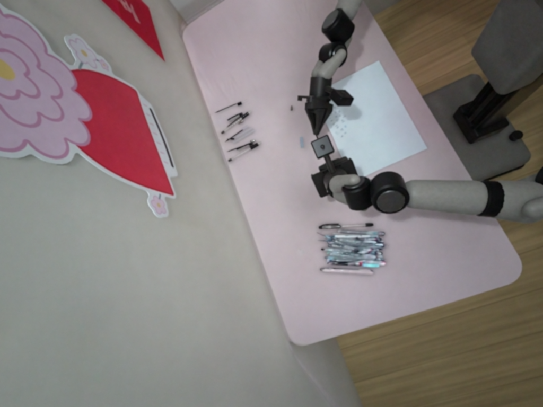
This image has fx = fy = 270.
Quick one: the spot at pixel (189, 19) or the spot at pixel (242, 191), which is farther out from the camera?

the spot at pixel (189, 19)

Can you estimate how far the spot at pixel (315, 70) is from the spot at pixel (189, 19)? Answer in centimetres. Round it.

approx. 89 centimeters

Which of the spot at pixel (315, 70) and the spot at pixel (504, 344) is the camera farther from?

the spot at pixel (504, 344)

